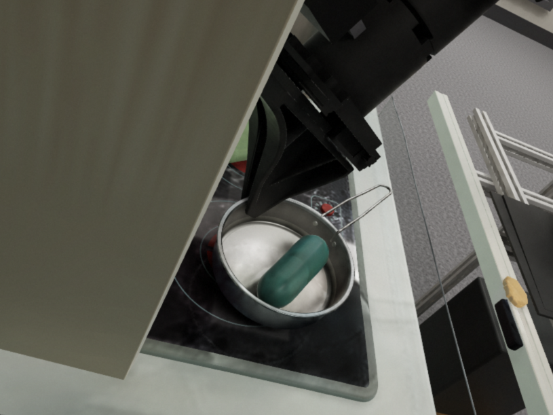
Which of the spot at pixel (229,340) and the spot at pixel (423,125) is the camera farther from? The spot at pixel (423,125)
Relative to the camera, is the spot at pixel (137,363) farther off than the spot at pixel (373,217)? No
Depth to the spot at pixel (278,365), please. Give it in centimeters. No need to be exact. Spell it out. Thirty-one centimetres
